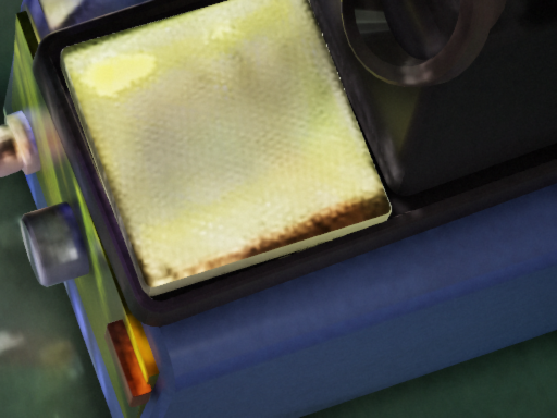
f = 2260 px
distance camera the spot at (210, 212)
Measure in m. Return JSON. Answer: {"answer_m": 0.599}
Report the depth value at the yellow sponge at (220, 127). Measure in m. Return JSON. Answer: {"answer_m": 0.607}
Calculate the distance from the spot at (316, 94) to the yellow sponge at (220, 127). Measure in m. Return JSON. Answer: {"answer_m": 0.028}
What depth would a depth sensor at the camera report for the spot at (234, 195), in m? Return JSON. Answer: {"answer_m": 0.601}
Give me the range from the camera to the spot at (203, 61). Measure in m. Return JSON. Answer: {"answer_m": 0.613}
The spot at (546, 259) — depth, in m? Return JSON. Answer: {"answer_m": 0.630}
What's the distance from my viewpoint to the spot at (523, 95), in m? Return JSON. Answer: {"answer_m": 0.599}
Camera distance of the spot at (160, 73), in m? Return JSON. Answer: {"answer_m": 0.610}
